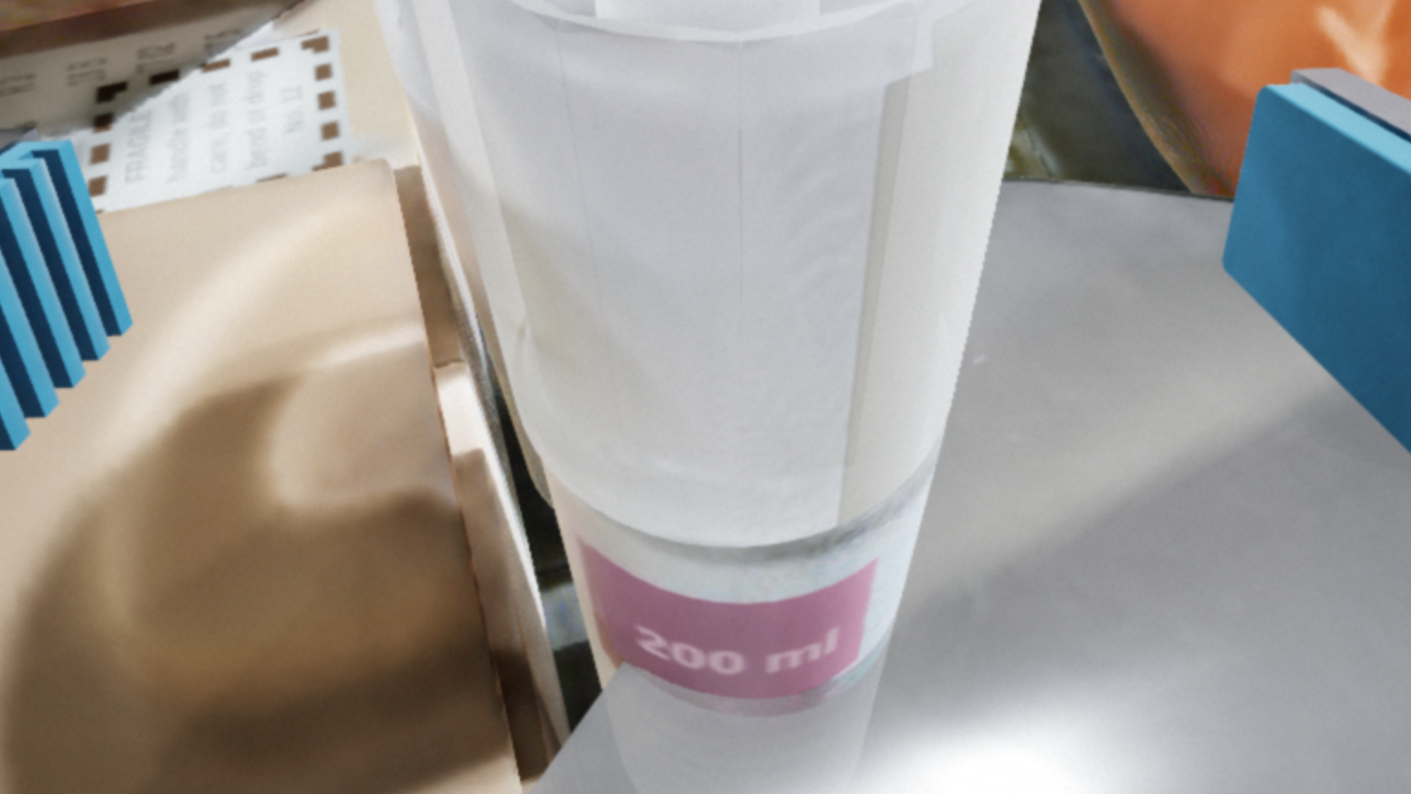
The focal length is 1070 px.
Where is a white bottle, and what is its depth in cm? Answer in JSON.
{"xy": [814, 583], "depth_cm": 12.2}
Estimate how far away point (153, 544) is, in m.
0.133
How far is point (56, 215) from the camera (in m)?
0.079
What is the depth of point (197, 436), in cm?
13.7
